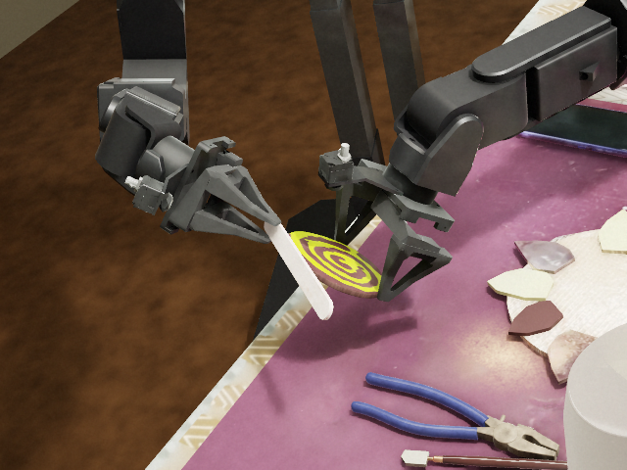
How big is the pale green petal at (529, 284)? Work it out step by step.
Real span: about 6.5 cm
Edges: (491, 278), (551, 289)
Span in the image = sqrt((551 - 491)^2 + (289 - 278)^2) = 61 px
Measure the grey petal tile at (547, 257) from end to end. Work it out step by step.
Real span: about 5.3 cm
Edges: (523, 257), (573, 257)
Span in the image = 573 - 523 = 50 px
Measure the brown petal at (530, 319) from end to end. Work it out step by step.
Real span: about 5.1 cm
Edges: (511, 324), (560, 312)
Span in the image = sqrt((560 - 511)^2 + (324 - 312)^2) = 50 px
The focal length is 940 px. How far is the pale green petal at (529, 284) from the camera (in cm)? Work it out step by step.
Distance = focal length * real span / span in the image = 940 * 6.5 / 61 = 100.2 cm
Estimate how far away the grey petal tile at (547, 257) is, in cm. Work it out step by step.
Distance = focal length * real span / span in the image = 940 * 5.3 / 50 = 99.6 cm
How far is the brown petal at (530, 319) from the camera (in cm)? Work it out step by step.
Distance = focal length * real span / span in the image = 940 * 5.1 / 50 = 95.9 cm
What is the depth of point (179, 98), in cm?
116.5
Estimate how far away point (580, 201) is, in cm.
110.4
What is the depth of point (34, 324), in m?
2.323
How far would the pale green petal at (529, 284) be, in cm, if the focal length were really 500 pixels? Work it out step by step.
Distance = focal length * real span / span in the image = 500 * 6.5 / 61 = 53.3 cm
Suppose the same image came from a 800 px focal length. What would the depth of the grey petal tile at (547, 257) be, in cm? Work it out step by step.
Distance = focal length * real span / span in the image = 800 * 5.3 / 50 = 84.8 cm
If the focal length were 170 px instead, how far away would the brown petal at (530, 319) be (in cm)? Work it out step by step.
Distance = focal length * real span / span in the image = 170 * 5.1 / 50 = 17.3 cm
